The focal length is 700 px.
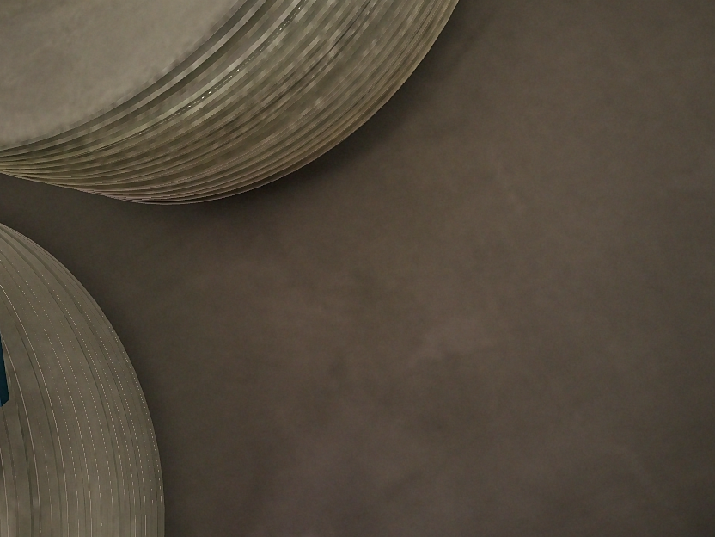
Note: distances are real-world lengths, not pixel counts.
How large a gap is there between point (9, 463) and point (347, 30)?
0.156 metres

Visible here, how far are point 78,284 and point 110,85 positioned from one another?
13.2 centimetres

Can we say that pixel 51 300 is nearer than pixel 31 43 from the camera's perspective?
No

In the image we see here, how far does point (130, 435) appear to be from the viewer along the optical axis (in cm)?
25.7

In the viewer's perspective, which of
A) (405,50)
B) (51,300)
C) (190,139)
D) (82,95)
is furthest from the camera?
(51,300)

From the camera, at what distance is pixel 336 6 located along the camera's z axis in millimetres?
189

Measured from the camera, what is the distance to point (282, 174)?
25.3 cm

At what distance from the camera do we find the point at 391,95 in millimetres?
241

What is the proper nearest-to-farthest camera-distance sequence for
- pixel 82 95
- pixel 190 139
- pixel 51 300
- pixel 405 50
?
pixel 82 95
pixel 190 139
pixel 405 50
pixel 51 300

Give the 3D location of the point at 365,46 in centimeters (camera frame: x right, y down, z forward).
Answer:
(0.2, -6.6, 20.9)

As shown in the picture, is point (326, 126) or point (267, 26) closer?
point (267, 26)

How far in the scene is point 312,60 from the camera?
198 mm

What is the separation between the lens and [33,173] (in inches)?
8.73

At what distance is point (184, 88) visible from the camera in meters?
0.179

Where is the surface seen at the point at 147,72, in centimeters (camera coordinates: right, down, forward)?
(-5.0, -4.7, 16.9)

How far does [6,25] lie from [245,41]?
0.240 feet

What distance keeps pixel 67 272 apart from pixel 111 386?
57 mm

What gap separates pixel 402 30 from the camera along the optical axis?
217 millimetres

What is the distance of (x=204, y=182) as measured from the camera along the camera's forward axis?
0.245 metres

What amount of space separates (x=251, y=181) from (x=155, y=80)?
0.274 ft

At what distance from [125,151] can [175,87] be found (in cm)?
3.4

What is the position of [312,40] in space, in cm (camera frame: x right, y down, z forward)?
(-1.2, -6.2, 19.1)

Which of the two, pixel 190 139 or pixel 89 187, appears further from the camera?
pixel 89 187
